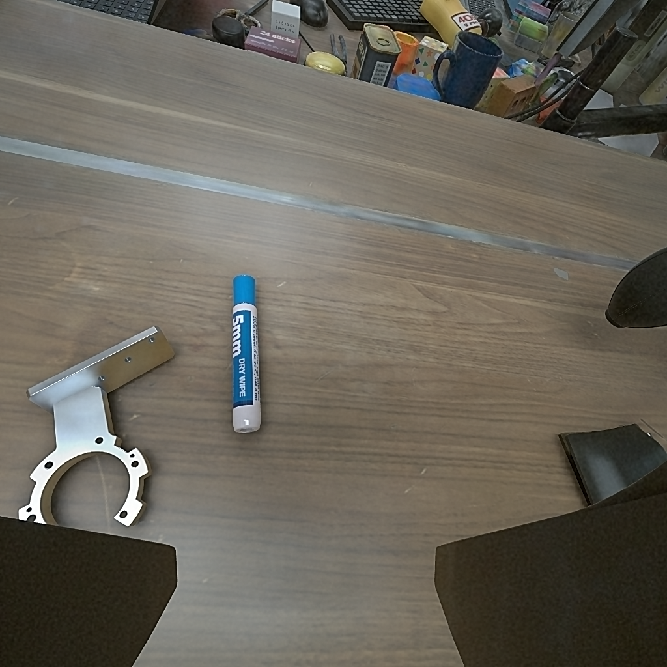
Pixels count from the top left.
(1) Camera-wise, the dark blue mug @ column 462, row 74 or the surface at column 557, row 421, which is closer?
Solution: surface at column 557, row 421
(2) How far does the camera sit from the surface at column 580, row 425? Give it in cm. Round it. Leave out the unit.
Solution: 28
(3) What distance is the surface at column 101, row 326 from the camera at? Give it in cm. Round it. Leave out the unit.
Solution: 24
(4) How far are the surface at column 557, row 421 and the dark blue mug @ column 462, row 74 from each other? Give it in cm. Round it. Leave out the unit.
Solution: 64
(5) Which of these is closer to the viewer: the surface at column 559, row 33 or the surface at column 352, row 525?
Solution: surface at column 352, row 525
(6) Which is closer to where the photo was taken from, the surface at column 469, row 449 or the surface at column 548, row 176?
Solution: surface at column 469, row 449
